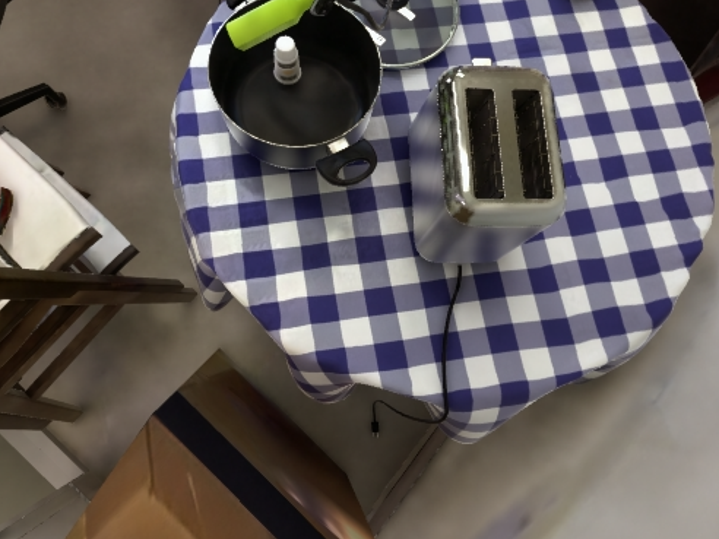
Question: How far would I have to move to get from the silver toaster at 463,195 to the green bottle at 268,25 in a straight line?
A) 94.6 cm B) 31.0 cm C) 54.2 cm
Answer: B

Question: how wide the silver toaster at 463,195 is?
A) 14.2 cm B) 29.0 cm C) 41.4 cm D) 20.3 cm
Answer: D

